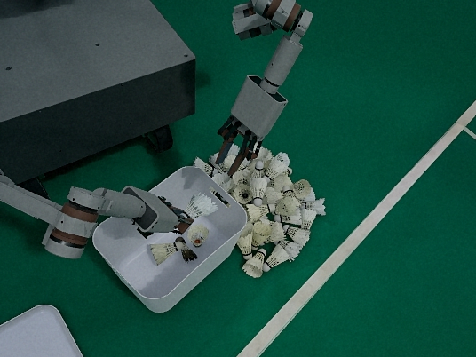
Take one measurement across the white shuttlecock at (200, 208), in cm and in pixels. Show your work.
Physical size ~ 5.9 cm
Edge pixels: (194, 219), (208, 197)
Apparent size = sqrt((208 - 194)**2 + (219 - 197)**2) = 26 px
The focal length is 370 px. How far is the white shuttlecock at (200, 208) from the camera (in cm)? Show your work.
Distance from the camera = focal length * physical size / apparent size = 370 * 5.9 / 26 = 84.0 cm
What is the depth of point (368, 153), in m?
1.42
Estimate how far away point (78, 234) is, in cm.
50.3
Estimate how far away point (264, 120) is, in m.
0.70
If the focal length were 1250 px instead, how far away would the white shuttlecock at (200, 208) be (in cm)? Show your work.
Distance from the camera = focal length * physical size / apparent size = 1250 * 5.9 / 26 = 283.7 cm
